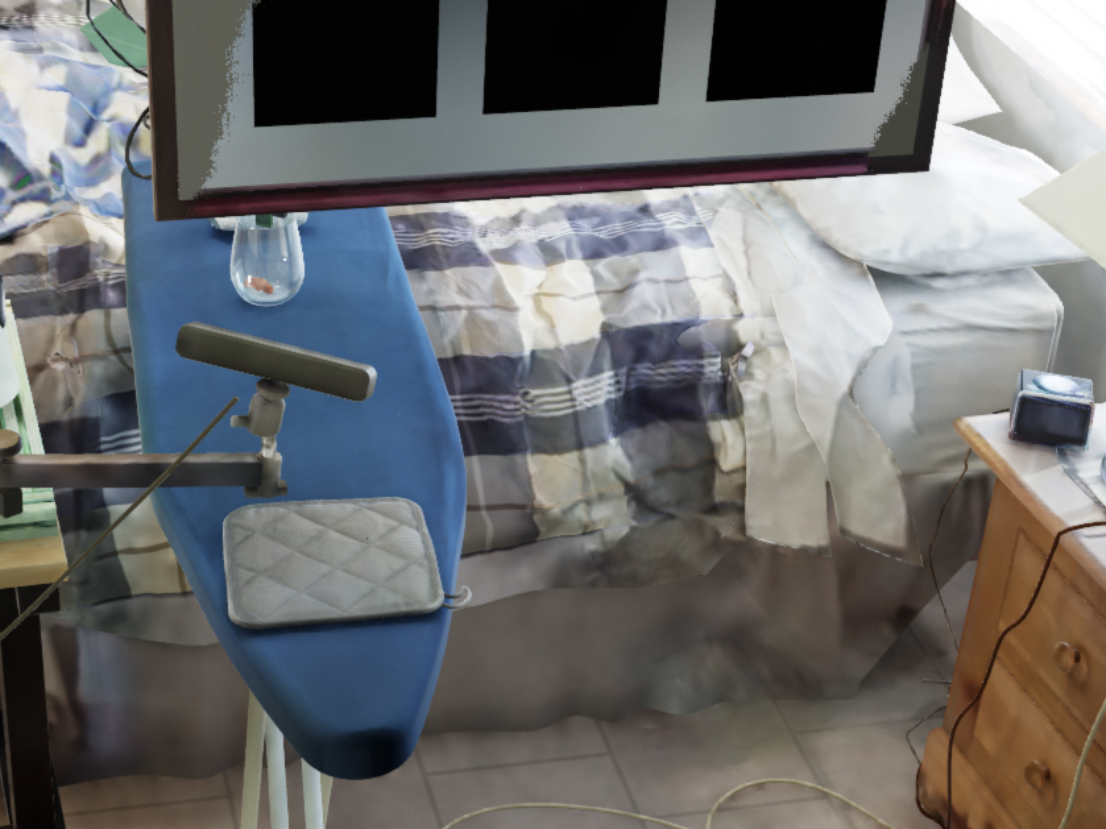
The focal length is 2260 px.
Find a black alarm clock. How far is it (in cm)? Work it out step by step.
Location: (1039, 407)
Edge pixels: (1011, 403), (1094, 416)
Size in the image = sqrt((1094 - 1011)**2 + (416 - 403)**2) = 84 px
True size ~ 12.0 cm
Distance = focal length * true size / size in the image = 2260 * 12.0 / 84 = 322.9 cm
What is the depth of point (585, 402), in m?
3.227
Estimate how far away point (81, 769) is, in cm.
337.4
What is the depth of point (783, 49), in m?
1.801
